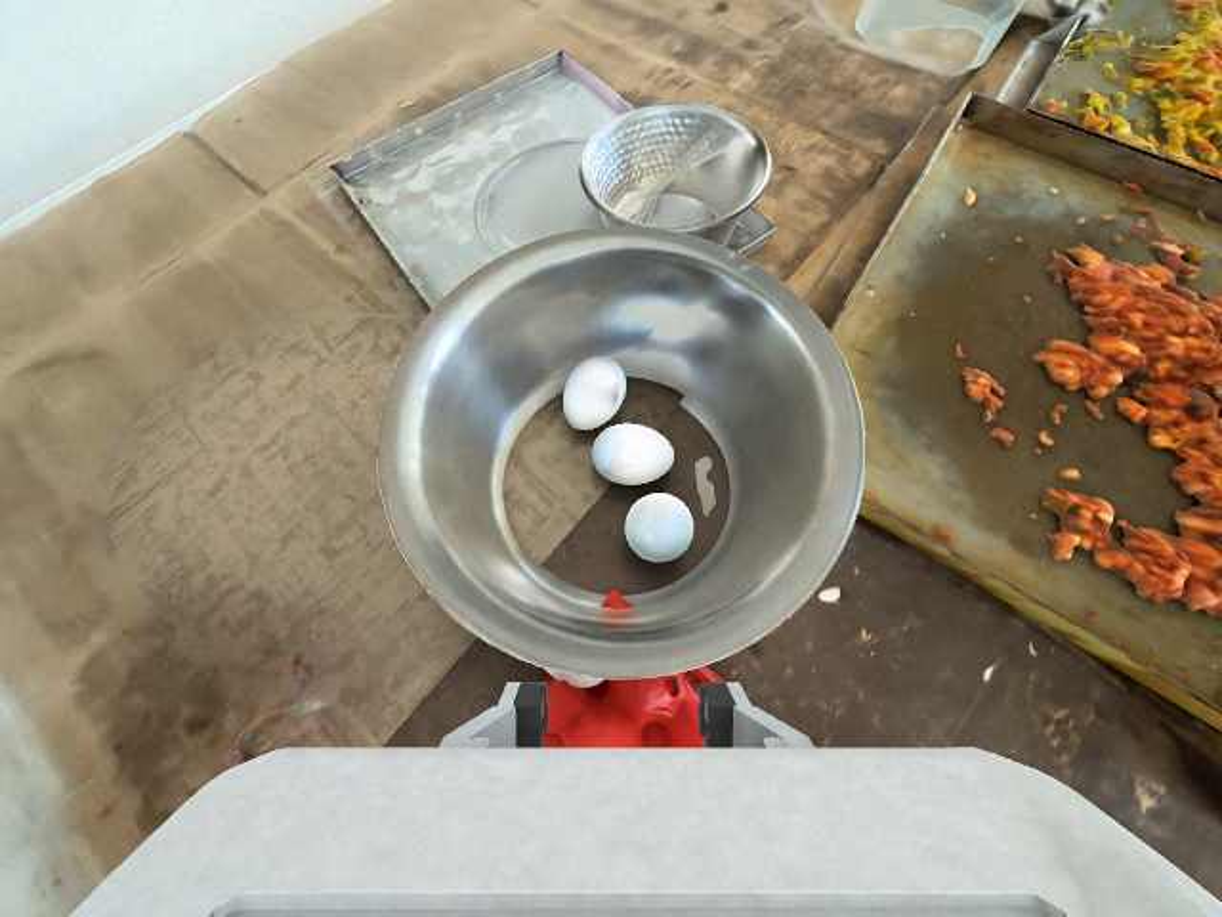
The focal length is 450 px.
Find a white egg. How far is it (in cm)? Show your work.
Pixel: (594, 386)
Edges: (567, 419), (619, 367)
Span in the image = sqrt((619 - 567)^2 + (419 - 367)^2) = 74 px
Real span: about 5.5 cm
Depth = focal length * real span / span in the image = 450 * 5.5 / 74 = 33.4 cm
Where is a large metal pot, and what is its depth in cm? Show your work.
Pixel: (808, 400)
Edges: (376, 452), (866, 452)
Span in the image = 866 - 376 = 490 px
Real span: about 24.4 cm
Depth = focal length * real span / span in the image = 450 * 24.4 / 490 = 22.4 cm
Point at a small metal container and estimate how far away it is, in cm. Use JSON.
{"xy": [667, 159], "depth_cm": 41.9}
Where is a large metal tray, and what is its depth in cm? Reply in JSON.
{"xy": [1018, 432], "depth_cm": 34.9}
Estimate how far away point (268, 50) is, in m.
0.563
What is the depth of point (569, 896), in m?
0.078
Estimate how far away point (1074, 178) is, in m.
0.432
